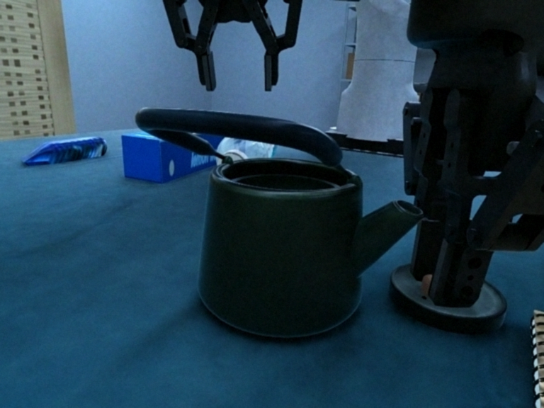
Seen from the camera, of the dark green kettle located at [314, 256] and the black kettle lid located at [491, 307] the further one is the black kettle lid.
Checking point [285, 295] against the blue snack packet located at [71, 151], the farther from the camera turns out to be the blue snack packet located at [71, 151].
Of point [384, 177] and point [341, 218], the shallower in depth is point [341, 218].
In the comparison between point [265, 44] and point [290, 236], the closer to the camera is point [290, 236].
